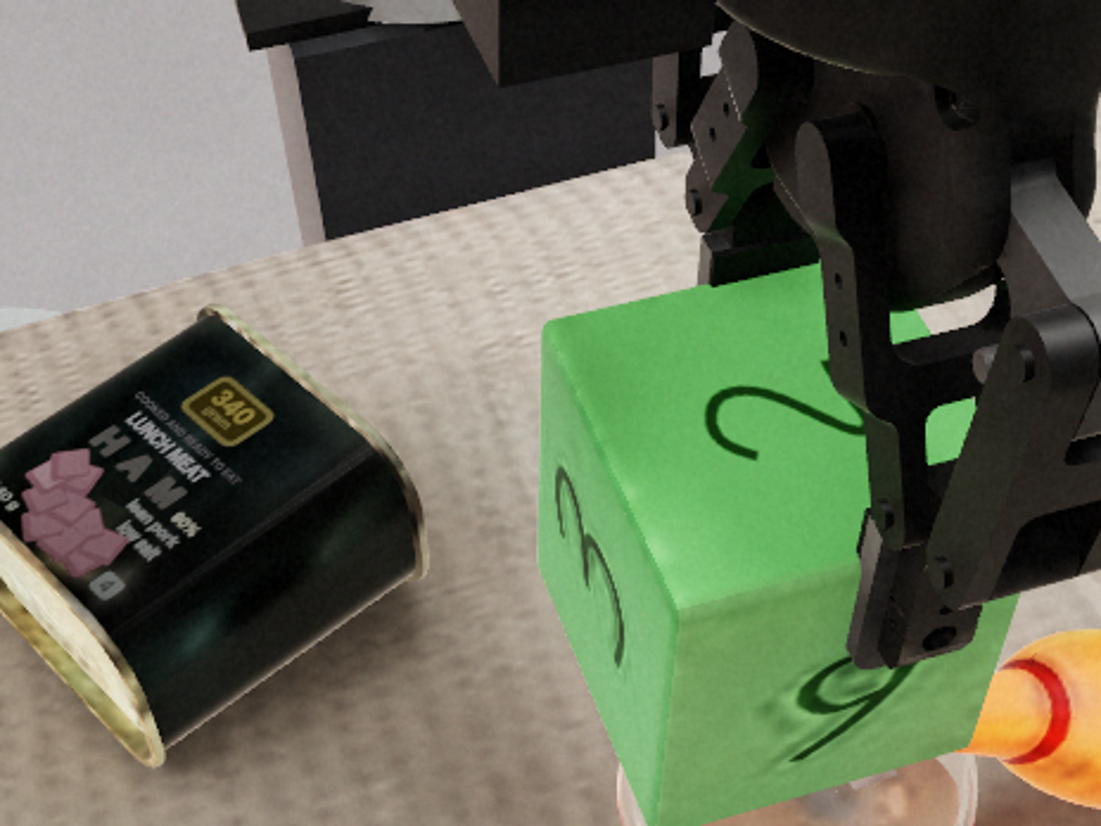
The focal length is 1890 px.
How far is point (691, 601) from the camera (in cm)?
31.1
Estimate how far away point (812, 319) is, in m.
0.349
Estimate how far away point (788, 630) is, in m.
0.323
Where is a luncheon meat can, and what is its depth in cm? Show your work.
Pixel: (214, 478)
Opposite edges: (94, 386), (290, 661)
Span in the image = sqrt((290 - 94)^2 + (661 - 386)^2) = 338 px
Actual span: about 9.2 cm
Distance from the camera = focal length * actual span / span in the image = 1890 * 9.2 / 338 = 51.4 cm
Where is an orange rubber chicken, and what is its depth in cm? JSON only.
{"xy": [1099, 755], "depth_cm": 42.5}
